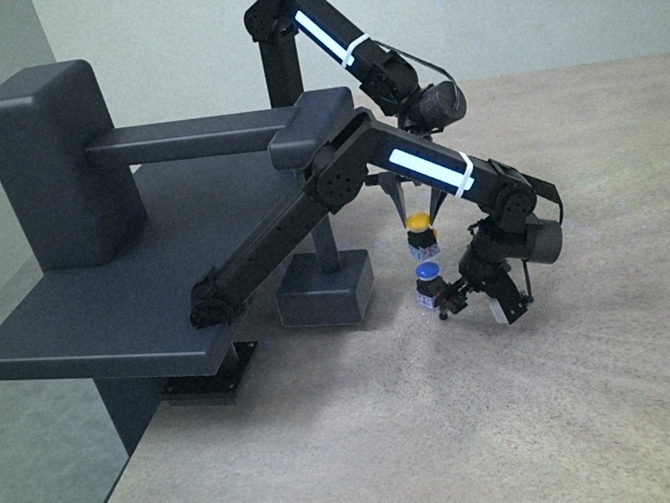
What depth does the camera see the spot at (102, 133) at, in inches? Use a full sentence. The camera depth at the spot at (102, 133) is 55.6 inches.
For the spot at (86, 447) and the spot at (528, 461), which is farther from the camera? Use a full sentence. From the camera's viewpoint, the farther of the spot at (86, 447) and the spot at (528, 461) is the spot at (86, 447).
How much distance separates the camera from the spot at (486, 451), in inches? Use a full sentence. From the lens, the spot at (486, 451) is about 44.0 inches away.
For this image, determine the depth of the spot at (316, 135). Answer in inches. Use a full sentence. The estimated depth of the spot at (316, 135) from the camera is 48.0 inches.
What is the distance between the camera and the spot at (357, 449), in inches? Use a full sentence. The photo places the spot at (357, 449) at a depth of 46.2 inches.
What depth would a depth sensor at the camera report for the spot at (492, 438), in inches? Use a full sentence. The camera sees the spot at (492, 438) at a depth of 44.7 inches.
